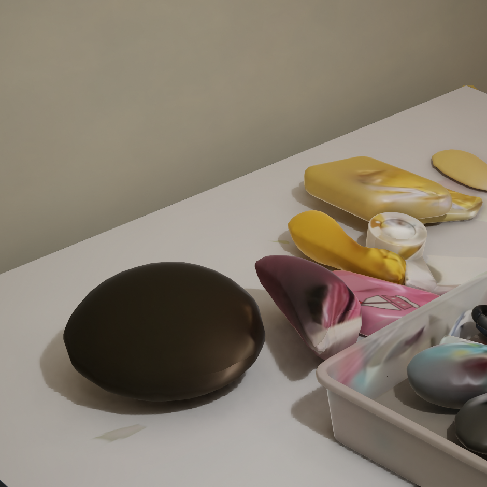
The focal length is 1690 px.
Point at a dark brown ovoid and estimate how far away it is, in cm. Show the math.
Position in the image: (179, 353)
Edge pixels: (68, 356), (258, 308)
Size in the image = sqrt((258 - 68)**2 + (356 - 308)**2) = 196 px
Actual size ~ 23.1 cm
Distance from the camera = focal length * actual size / size in the image = 1690 * 23.1 / 196 = 199.2 cm
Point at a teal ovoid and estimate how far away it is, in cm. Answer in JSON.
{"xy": [464, 363], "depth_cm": 186.8}
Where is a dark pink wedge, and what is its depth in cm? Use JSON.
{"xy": [324, 294], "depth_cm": 201.2}
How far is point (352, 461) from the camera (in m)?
1.892
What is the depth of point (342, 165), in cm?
240.9
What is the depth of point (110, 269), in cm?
234.0
